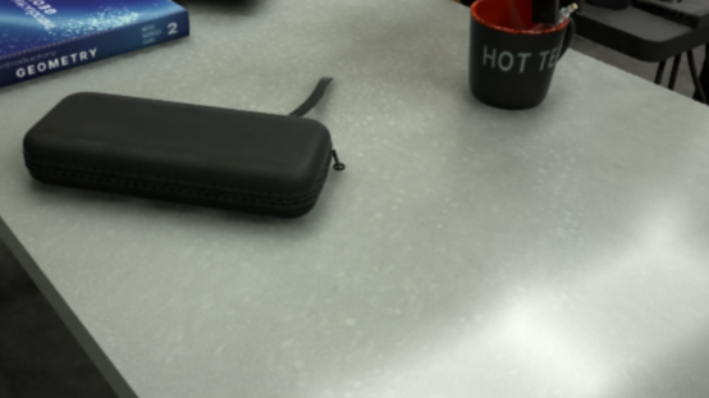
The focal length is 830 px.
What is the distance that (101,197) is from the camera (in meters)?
0.636

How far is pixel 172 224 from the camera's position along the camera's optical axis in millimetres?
612

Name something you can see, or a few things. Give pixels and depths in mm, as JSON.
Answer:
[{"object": "black zippered case", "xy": [197, 173], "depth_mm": 601}]

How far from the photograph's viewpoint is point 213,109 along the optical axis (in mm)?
670

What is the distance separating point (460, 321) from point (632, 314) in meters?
0.115

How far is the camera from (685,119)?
2.566 feet

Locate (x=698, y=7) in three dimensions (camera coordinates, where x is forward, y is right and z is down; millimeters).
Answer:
(921, 372, -209)

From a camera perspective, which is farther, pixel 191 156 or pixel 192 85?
pixel 192 85

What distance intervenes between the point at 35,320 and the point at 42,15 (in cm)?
87.7

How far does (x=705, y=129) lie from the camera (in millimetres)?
768

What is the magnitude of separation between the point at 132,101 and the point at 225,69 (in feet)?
0.565

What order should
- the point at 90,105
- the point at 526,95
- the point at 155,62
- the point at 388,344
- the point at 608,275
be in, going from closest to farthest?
the point at 388,344
the point at 608,275
the point at 90,105
the point at 526,95
the point at 155,62

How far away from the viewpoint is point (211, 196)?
0.610m

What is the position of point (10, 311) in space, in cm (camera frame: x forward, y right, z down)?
(157.5, -66.3, 21.8)

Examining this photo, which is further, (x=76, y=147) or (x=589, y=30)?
(x=589, y=30)

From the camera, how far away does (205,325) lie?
52.6 cm

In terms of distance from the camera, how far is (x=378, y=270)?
58.0 cm

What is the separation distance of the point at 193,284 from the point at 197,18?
0.464 metres
